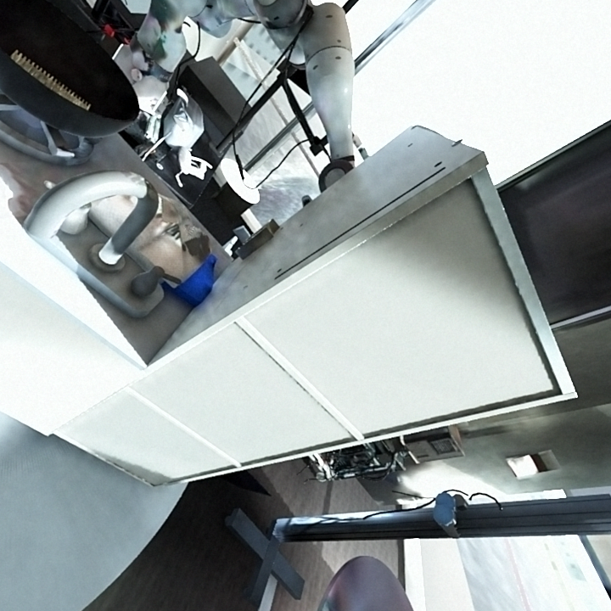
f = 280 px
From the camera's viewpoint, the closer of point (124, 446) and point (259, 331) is point (259, 331).
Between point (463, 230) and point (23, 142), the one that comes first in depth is point (463, 230).
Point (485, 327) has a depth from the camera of 0.241 m.
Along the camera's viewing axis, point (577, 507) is 0.976 m out.
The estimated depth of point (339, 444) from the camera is 0.380 m.
